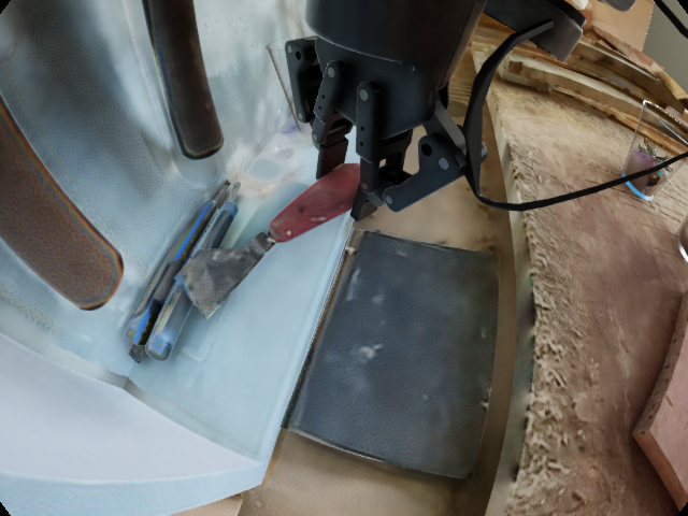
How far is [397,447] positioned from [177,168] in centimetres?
21.8

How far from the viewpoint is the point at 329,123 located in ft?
0.528

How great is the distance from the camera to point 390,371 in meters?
0.151

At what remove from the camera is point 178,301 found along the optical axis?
15.8 cm

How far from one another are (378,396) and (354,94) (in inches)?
6.25

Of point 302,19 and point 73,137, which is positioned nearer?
point 73,137

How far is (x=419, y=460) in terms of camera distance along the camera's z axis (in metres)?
0.121

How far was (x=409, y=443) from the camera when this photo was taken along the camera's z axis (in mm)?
127

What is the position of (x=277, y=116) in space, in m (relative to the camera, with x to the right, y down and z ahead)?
(-0.071, -0.151, 0.281)

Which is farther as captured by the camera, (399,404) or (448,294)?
(448,294)

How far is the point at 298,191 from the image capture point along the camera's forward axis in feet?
0.745

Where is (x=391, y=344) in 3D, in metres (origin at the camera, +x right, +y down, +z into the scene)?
(0.027, 0.049, 0.159)

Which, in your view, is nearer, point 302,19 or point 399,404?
point 399,404

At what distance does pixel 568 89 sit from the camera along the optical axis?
0.824 feet

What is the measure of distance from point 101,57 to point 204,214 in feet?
0.440

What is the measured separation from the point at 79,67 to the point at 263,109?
19.0 cm

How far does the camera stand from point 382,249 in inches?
7.75
